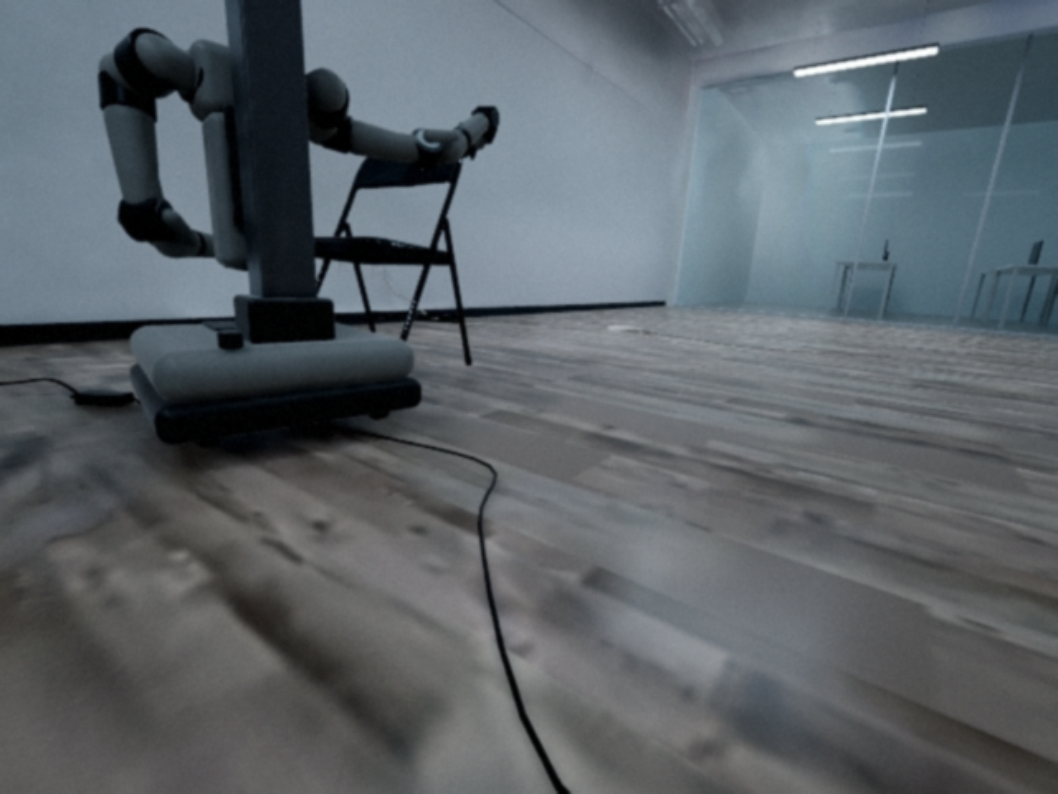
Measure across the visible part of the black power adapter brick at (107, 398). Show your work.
True size ~ 14.7 cm
Endpoints: (69, 398), (130, 398)
Size in pixels = 130 - 69 = 61 px
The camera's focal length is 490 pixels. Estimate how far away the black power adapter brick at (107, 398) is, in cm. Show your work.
Distance = focal length * true size / size in pixels = 490 * 14.7 / 61 = 118.1 cm
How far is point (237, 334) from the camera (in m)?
0.860
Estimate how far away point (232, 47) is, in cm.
87.9
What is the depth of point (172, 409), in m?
0.806
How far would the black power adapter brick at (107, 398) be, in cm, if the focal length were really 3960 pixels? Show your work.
Distance = focal length * true size / size in pixels = 3960 * 14.7 / 61 = 954.3 cm
